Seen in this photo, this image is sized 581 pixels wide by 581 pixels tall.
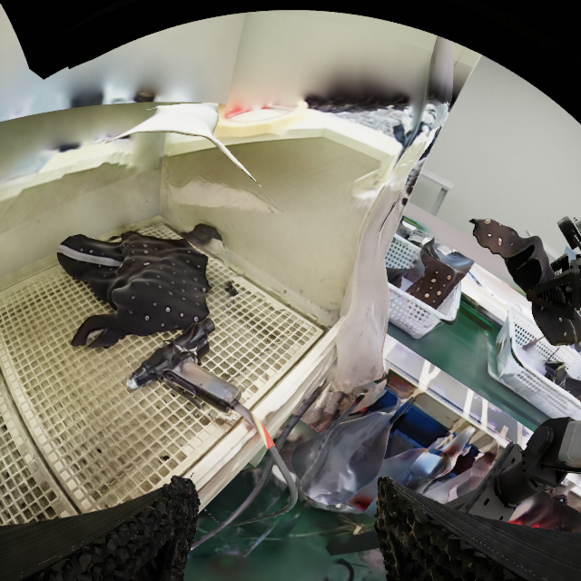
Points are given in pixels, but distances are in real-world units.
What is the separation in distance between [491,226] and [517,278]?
0.347ft

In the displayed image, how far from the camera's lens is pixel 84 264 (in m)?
0.44

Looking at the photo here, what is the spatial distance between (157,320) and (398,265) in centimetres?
69.5

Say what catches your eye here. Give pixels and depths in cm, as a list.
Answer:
- white mesh basket (401, 305): 62.7 cm
- grey cable (293, 496): 28.5 cm

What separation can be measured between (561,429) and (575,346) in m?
1.03

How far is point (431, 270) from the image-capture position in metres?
0.67

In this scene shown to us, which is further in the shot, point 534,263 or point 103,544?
point 534,263

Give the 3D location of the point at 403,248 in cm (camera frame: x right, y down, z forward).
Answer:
(33.4, -12.5, 83.5)

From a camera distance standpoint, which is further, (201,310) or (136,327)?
(201,310)

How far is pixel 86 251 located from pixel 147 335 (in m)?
0.20

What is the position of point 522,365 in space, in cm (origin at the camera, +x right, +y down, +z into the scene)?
(51.4, 16.6, 50.9)

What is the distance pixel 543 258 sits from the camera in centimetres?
30.9

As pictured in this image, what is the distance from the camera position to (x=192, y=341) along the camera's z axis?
372 mm

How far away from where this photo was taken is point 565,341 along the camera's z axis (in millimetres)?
293

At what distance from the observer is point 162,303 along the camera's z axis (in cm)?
39.0

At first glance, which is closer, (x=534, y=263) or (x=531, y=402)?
(x=534, y=263)

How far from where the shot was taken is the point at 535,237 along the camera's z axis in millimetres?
324

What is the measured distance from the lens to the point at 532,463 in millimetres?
249
